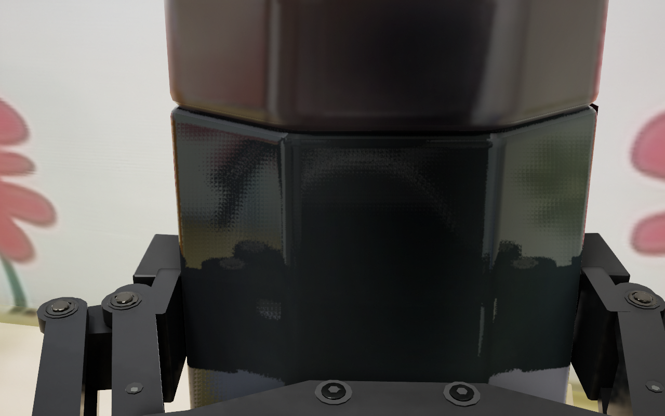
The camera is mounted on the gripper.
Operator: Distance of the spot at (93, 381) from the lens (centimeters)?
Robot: Close to 12.3 cm.
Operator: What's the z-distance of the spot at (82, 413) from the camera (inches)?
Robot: About 3.9 in from the camera.
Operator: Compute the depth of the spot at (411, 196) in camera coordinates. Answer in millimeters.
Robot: It's 103 mm away.
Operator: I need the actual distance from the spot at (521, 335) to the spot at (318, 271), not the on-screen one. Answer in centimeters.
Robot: It's about 3.6 cm.
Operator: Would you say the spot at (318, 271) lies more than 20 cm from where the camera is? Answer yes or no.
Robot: No
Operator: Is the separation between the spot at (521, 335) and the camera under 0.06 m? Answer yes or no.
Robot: No
